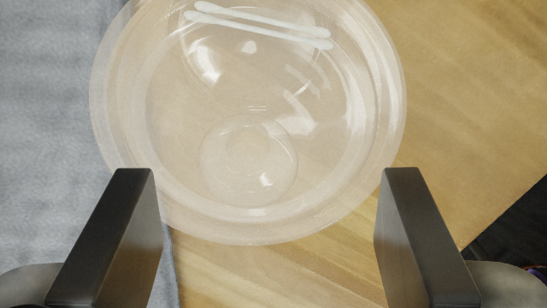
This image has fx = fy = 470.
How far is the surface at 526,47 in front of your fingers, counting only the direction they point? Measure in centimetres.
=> roughly 14.3 cm
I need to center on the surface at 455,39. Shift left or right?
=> right
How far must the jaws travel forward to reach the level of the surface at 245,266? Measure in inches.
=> roughly 5.5 in
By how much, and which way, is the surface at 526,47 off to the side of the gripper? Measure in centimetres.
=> right by 12.7 cm
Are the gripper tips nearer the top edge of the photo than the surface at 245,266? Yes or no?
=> yes
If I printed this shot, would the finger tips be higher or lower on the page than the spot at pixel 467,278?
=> higher
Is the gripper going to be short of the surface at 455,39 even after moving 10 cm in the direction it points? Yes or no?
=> yes
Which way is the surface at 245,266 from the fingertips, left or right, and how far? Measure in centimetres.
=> left by 1.6 cm
